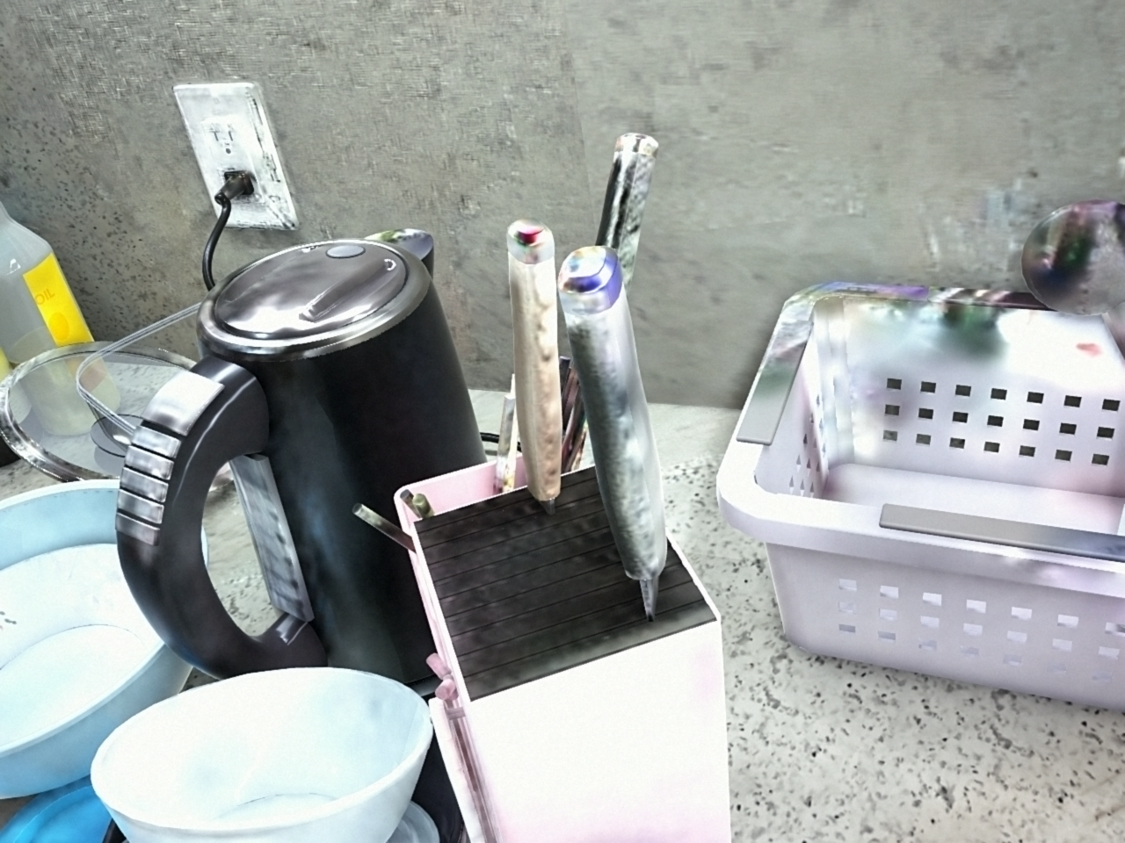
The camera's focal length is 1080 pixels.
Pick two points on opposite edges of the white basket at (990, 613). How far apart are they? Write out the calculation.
Real size ~ 23.7 cm
Edges: (917, 672), (934, 286)
Apparent size = sqrt((934 - 917)**2 + (672 - 286)**2) = 386 px
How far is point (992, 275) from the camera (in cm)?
69.6
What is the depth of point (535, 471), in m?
0.388
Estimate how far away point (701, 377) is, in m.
0.815
